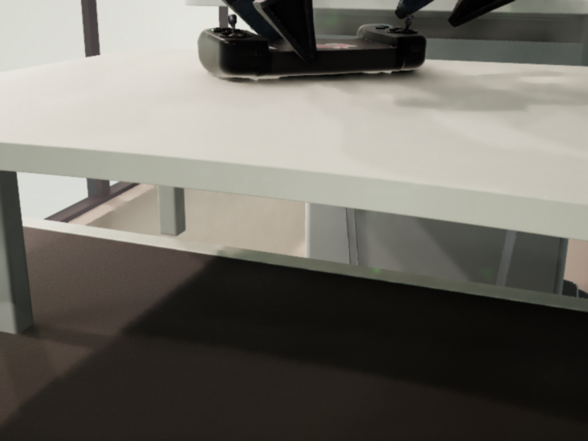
Between the black remote control at x=380, y=53 and the surface at x=530, y=253, the object deeper in the scene is the surface at x=530, y=253.
Measured point to point, the surface at x=406, y=241 and the black remote control at x=380, y=53 are 524 mm apart.
The surface at x=476, y=343 appears at a camera distance of 662 mm.
Of the two, the surface at x=406, y=241 and the surface at x=253, y=223, the one nearest the camera is the surface at x=406, y=241.
Checking the surface at x=393, y=80 against the surface at x=299, y=102, the farther from the camera turns out to be the surface at x=393, y=80.
The surface at x=168, y=307 and the surface at x=299, y=102 sit about 251 mm from each other.
Measured from the camera, the surface at x=168, y=307 is 729 mm away.
The direct distance between the surface at x=253, y=223 and the surface at x=393, y=80 works out to 1740 mm.
